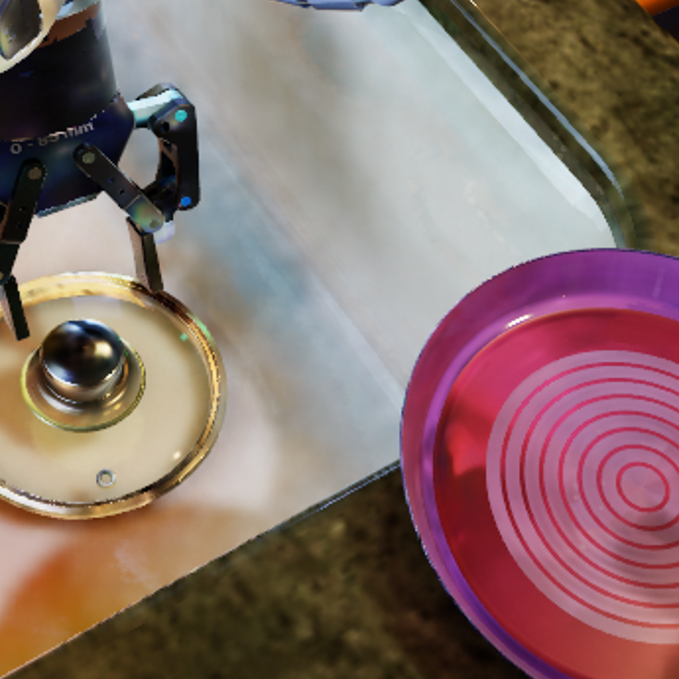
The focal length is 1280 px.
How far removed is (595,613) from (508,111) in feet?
0.822

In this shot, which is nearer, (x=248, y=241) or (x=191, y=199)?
(x=191, y=199)

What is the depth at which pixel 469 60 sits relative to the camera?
606 millimetres

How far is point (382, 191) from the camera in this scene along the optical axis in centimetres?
68.0

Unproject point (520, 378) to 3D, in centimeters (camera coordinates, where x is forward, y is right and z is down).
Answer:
(48.6, 6.8, 1.5)

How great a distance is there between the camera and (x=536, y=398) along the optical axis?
48.2 centimetres

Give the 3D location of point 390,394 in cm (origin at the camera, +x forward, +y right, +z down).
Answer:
(72.6, 2.9, 3.1)

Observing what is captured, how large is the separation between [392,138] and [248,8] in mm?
136

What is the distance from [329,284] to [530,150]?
0.648 feet

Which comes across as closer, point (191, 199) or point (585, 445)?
point (585, 445)

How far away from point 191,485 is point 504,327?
252mm

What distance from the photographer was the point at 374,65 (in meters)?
0.644

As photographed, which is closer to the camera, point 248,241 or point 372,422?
point 372,422

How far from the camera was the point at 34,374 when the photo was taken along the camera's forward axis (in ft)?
2.206

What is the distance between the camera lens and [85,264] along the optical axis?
0.757 metres

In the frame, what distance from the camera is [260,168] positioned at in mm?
782

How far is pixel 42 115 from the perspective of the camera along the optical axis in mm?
537
